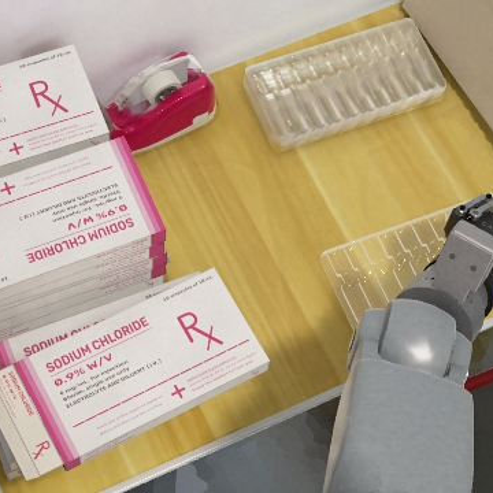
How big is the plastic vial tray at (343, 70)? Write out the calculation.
Real size ≈ 21.3 cm
Opposite edges: (255, 112), (432, 55)
Apparent size = √((432 − 255)² + (112 − 55)²) = 186 px
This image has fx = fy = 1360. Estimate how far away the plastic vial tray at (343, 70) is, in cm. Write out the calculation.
Depth = focal length × real size / apparent size = 1360 × 21.3 / 186 = 155.7 cm
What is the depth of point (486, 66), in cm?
147.8
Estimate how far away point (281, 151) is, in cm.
149.5
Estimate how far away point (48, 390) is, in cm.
122.0
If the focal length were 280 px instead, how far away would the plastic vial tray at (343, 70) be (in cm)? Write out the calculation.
Depth = focal length × real size / apparent size = 280 × 21.3 / 186 = 32.1 cm
